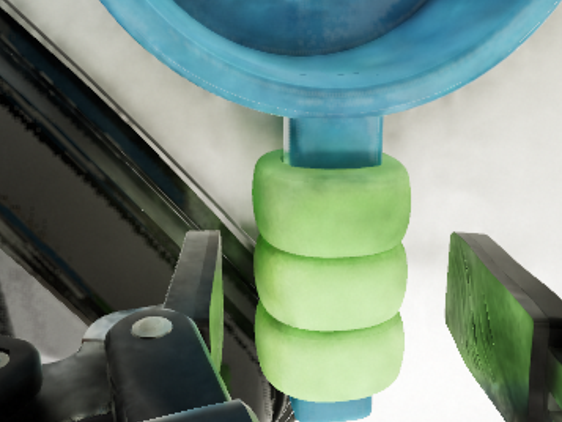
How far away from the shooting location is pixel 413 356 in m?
0.187

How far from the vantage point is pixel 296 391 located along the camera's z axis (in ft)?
0.438

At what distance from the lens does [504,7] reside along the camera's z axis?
0.124 meters

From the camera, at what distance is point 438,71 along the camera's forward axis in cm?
12.2

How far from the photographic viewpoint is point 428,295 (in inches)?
7.11

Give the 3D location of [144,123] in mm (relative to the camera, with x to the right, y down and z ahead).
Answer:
(-40, -26, 161)

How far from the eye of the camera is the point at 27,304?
12.0 cm

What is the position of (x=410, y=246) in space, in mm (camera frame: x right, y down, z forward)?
(38, 9, 176)

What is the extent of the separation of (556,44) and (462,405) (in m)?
0.114

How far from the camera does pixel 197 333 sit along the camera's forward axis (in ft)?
0.250

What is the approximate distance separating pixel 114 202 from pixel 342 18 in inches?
3.13

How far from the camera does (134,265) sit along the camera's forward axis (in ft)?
0.463

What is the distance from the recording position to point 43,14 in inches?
5.89

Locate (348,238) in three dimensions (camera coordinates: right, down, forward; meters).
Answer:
(0.014, 0.005, 0.121)
